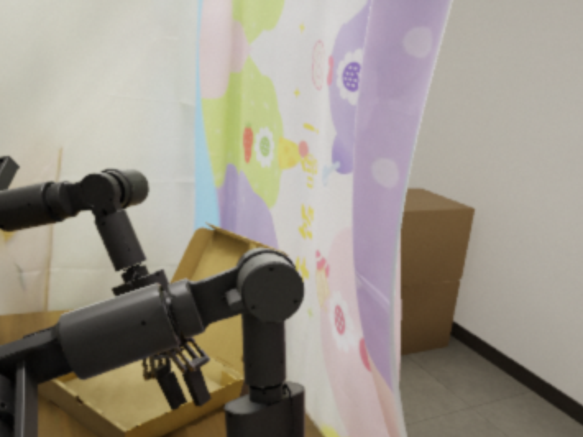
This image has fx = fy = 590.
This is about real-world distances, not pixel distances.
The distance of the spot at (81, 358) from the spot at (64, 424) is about 0.52 m.
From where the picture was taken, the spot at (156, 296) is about 0.58 m away.
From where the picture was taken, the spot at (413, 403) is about 2.48 m away.
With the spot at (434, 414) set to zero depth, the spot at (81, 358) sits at -1.84 m.
